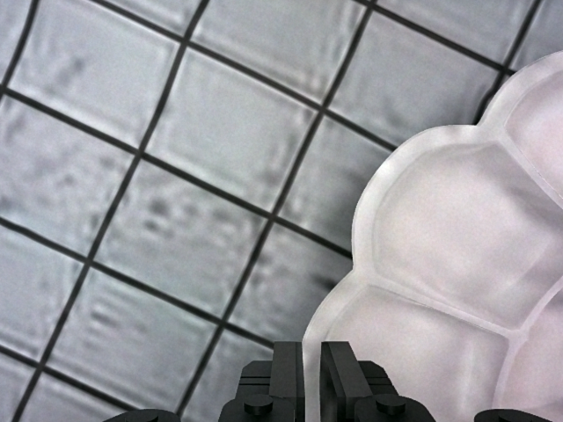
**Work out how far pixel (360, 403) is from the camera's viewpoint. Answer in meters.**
~0.093 meters.

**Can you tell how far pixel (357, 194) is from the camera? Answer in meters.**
~0.176 meters.

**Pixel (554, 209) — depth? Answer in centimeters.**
~13.2 centimeters.

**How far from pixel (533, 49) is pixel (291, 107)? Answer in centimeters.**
~8.1 centimeters.

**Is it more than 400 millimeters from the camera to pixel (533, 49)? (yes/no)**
No.

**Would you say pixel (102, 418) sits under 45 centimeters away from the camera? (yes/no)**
Yes.

